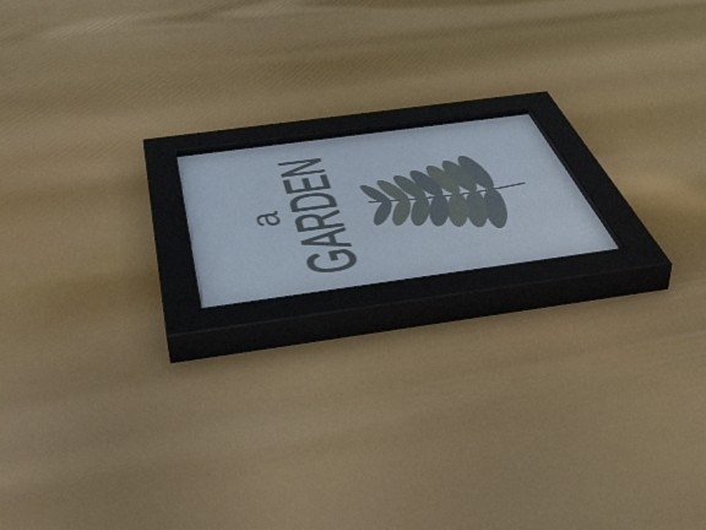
does point (x=519, y=131) sit further than 100 cm away from the lens
no
How far is point (x=573, y=277) from me, looking through this camera? In cm, please. Digits only.
47.0
point (x=412, y=155) further than 75 cm from cam
no
Quick one: depth of point (x=489, y=309)? In cm, please. Digits only.
47.1
